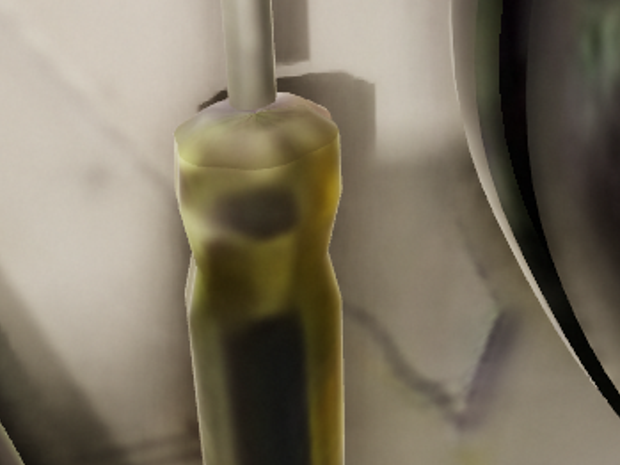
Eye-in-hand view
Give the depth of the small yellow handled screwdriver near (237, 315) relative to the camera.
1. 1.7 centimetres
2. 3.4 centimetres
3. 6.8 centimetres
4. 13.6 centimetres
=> 4. 13.6 centimetres
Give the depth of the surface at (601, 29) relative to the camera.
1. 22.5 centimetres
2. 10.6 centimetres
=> 2. 10.6 centimetres
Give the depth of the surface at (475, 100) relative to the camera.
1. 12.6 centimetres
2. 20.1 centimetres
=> 1. 12.6 centimetres
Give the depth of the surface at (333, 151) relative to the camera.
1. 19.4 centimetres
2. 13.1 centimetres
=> 2. 13.1 centimetres
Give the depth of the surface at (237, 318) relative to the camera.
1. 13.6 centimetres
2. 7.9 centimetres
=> 1. 13.6 centimetres
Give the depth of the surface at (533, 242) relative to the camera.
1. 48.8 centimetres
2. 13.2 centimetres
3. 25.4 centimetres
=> 2. 13.2 centimetres
